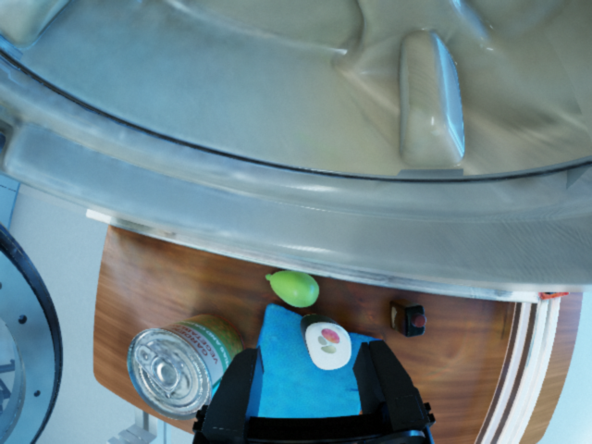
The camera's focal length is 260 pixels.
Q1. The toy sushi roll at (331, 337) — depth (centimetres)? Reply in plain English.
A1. The depth is 16 cm.

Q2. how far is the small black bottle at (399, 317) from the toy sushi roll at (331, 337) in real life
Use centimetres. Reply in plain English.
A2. It comes to 6 cm.

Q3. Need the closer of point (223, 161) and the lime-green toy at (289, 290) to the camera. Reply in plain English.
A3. Point (223, 161) is closest.

